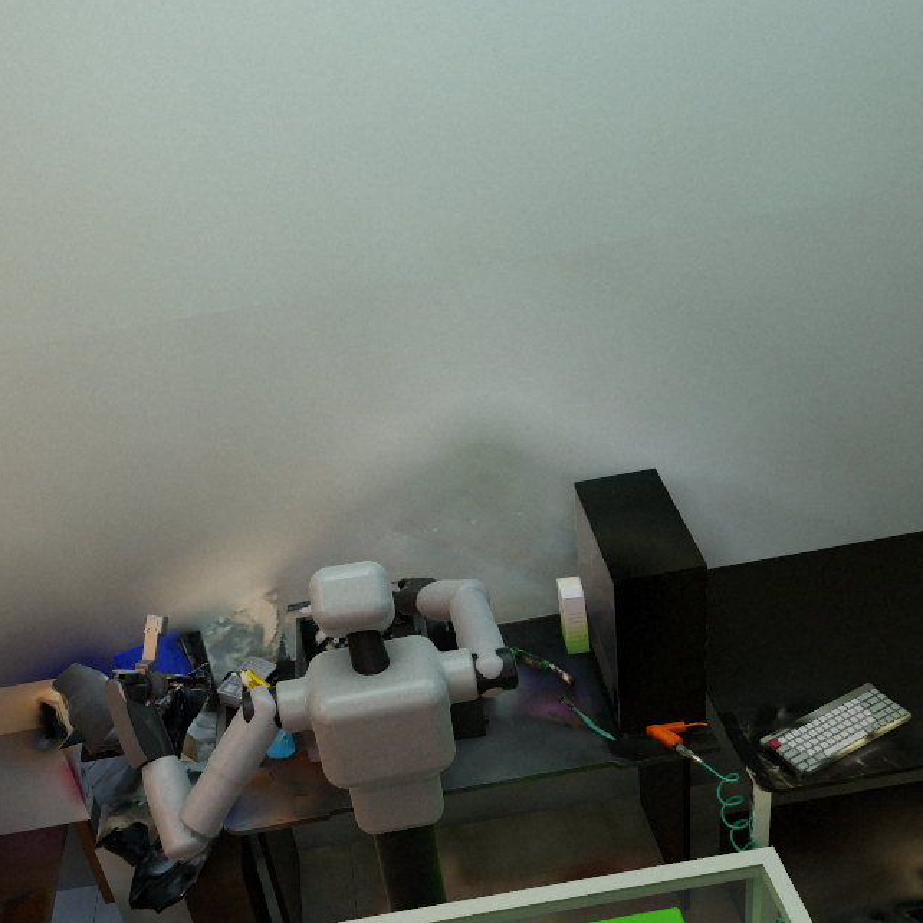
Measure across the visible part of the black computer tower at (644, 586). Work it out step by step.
True span ≈ 59.9 cm
Edges: (629, 473), (664, 722)
Span in the image = √((664 - 629)² + (722 - 473)²) = 251 px
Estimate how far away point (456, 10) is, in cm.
227.5
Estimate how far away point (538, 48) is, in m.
2.327
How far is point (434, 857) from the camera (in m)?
2.400
